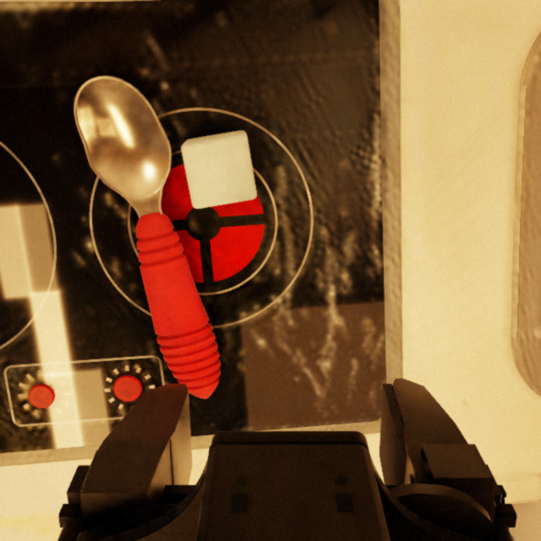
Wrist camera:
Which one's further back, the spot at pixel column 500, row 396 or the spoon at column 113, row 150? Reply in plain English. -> From the camera's viewpoint, the farther of the spot at pixel column 500, row 396 and the spoon at column 113, row 150 is the spot at pixel column 500, row 396.
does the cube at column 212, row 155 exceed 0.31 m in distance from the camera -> no
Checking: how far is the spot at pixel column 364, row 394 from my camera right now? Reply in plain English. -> From where the picture was taken, the spot at pixel column 364, row 394 is about 0.289 m away.
